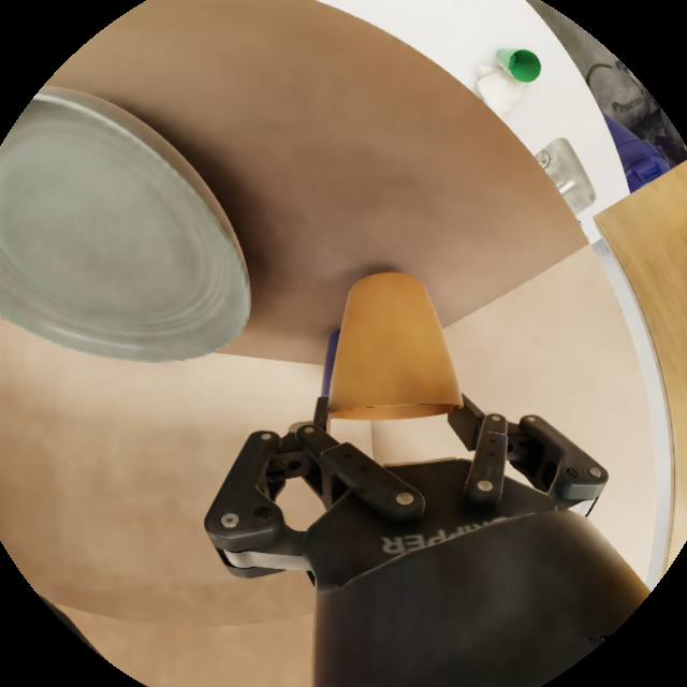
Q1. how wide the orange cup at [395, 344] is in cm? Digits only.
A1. 6.0

